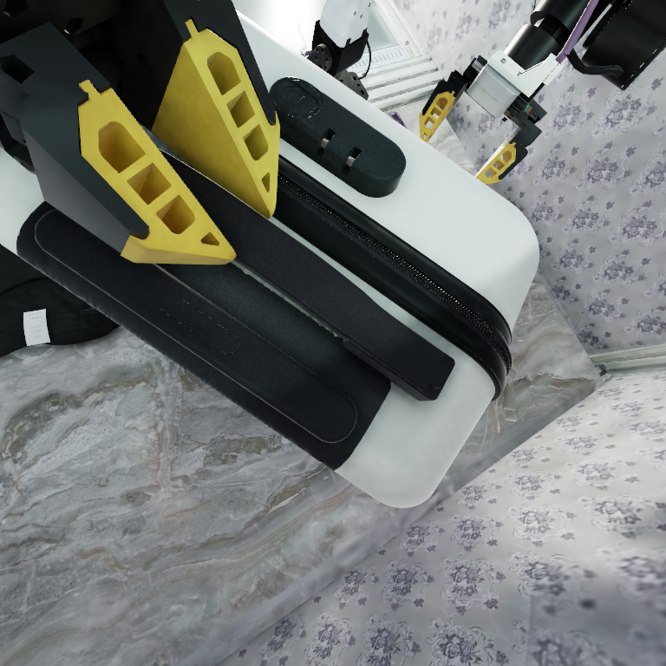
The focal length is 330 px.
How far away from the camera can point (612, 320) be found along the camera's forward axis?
65.9 centimetres

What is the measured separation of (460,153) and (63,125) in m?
0.801

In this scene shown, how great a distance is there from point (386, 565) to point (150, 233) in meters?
0.538

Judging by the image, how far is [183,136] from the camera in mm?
136

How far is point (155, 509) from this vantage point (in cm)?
47.7

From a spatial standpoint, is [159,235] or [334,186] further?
[334,186]

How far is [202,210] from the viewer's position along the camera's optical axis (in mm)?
117

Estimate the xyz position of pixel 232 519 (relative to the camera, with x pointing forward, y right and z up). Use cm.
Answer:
(49.2, -15.1, -28.1)

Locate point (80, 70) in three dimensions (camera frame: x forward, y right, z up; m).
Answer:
(0.085, -0.066, 0.068)

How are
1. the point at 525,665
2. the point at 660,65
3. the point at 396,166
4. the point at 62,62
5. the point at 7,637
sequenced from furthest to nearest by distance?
the point at 660,65 > the point at 7,637 > the point at 525,665 > the point at 396,166 > the point at 62,62

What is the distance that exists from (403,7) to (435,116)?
11.63 inches

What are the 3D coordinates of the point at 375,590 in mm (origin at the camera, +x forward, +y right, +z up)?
(435, 57, -344)

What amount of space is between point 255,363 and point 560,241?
0.769 meters

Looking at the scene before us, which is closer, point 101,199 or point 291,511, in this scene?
point 101,199

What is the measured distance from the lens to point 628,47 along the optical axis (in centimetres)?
30.7

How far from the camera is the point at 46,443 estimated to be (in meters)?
0.469

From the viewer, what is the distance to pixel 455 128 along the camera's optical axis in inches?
31.01

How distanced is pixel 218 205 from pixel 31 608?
61.4 centimetres

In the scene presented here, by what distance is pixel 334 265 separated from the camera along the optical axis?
0.167 m

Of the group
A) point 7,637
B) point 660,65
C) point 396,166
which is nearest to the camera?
point 396,166

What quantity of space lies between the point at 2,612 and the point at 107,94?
2.149 feet

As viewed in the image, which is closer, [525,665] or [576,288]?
[525,665]

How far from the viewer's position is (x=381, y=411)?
15.7 cm
